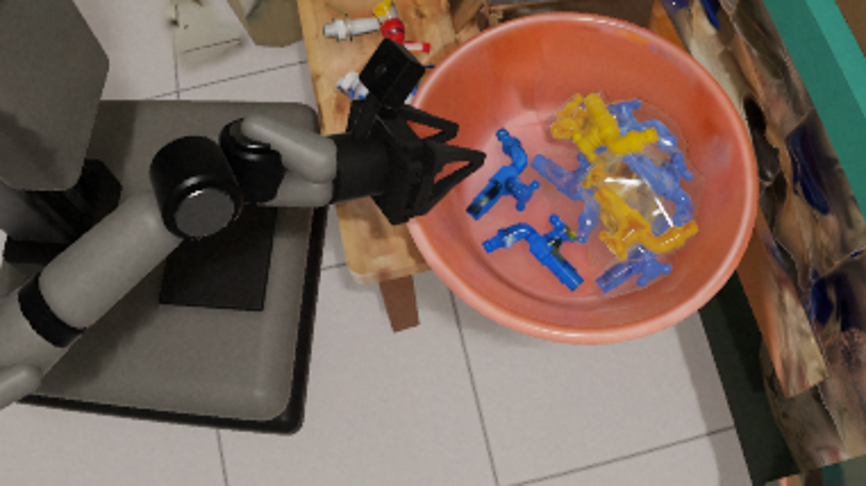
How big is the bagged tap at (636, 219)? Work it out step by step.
Real span ≈ 10.4 cm
Edges: (586, 226), (683, 213)
Span in pixels = √((683 − 586)² + (226 − 213)²) = 98 px
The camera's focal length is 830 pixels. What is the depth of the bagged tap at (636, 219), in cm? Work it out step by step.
Distance from the camera = focal length × real span ÷ span in pixels = 830 × 10.4 ÷ 98 = 88.1 cm
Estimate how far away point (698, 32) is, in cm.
92.5
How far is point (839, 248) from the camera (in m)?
0.769
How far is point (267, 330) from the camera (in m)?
1.073
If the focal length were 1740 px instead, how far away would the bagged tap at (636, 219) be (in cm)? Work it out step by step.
Distance from the camera = focal length × real span ÷ span in pixels = 1740 × 10.4 ÷ 98 = 184.7 cm
